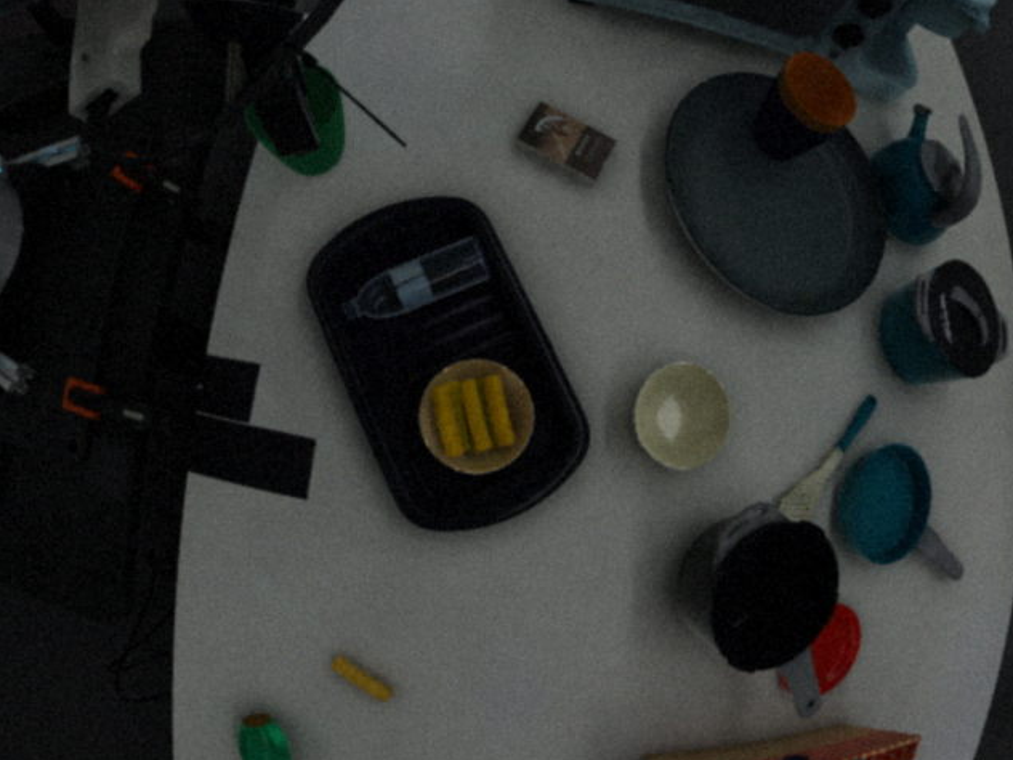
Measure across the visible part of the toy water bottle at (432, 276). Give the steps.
Real size ≈ 11.6 cm
Edges: (344, 311), (485, 255)
Size in pixels = √((485 - 344)² + (311 - 255)²) = 152 px
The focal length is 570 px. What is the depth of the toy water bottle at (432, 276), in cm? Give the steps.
Distance from the camera = focal length · real size / size in pixels = 570 · 11.6 / 152 = 43.5 cm
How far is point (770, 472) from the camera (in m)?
0.429
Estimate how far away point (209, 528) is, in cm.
41.1
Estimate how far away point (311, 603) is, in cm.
39.9
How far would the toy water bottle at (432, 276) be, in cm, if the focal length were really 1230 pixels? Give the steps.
Distance from the camera = focal length · real size / size in pixels = 1230 · 11.6 / 152 = 93.9 cm
